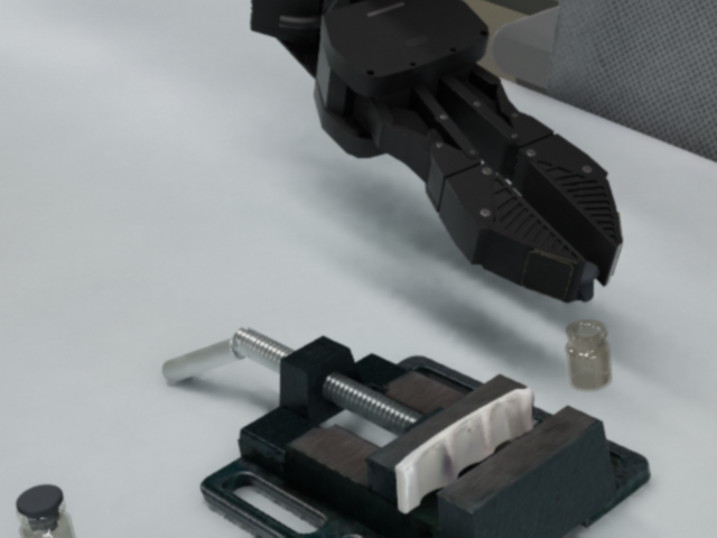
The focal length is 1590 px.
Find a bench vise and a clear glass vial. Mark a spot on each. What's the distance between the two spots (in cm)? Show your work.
Bench vise: at (483, 472), depth ≈ 62.5 cm
Clear glass vial: at (583, 374), depth ≈ 74.6 cm
Offset in the image plane ≈ 5.3 cm
Depth offset = 74.6 - 62.5 = 12.1 cm
Total distance = √(offset in the image plane² + depth offset²) = √(5.3² + 12.1²) = 13.2 cm
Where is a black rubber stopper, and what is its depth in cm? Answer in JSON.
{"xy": [30, 501], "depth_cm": 65.1}
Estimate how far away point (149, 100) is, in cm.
113.6
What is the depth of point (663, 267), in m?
0.854
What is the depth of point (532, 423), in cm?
68.1
